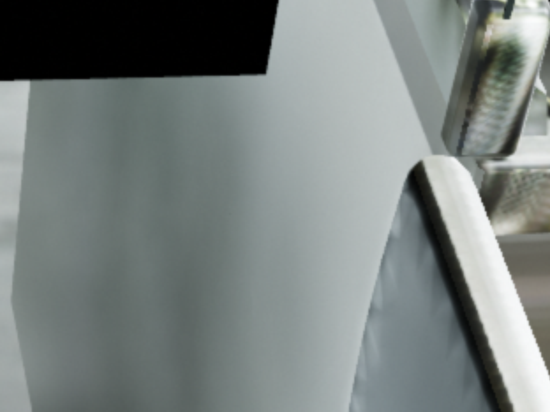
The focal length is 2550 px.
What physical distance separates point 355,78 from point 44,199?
2.507 ft

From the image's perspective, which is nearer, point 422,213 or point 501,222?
point 422,213

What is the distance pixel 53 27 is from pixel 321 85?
49.0 centimetres

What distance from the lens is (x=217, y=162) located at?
1181mm

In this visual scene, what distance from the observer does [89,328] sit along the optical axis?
154.2 centimetres

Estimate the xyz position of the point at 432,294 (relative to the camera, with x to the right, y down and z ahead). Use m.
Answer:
(0.026, 0.015, 0.418)

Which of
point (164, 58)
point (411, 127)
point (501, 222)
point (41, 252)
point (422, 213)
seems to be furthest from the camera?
point (41, 252)

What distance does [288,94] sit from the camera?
1.05 metres

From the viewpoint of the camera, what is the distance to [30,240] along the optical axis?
175.9 centimetres

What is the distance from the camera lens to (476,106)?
791mm

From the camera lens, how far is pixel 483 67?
781 millimetres

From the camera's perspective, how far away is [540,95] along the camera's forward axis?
2.659 feet

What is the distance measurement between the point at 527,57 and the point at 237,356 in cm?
40.3

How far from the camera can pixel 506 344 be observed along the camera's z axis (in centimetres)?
40.0

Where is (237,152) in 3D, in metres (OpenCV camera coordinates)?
(-0.017, -0.024, 1.142)

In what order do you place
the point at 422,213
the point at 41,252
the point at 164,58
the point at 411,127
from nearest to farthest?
the point at 422,213, the point at 164,58, the point at 411,127, the point at 41,252

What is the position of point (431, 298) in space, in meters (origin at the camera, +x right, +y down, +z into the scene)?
(0.026, 0.015, 0.419)

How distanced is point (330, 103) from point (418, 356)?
22.14 inches

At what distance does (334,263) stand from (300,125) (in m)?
0.07

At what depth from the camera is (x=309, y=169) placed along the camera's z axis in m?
1.02

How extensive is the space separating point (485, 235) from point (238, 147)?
0.72 meters

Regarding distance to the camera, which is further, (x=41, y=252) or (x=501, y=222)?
(x=41, y=252)
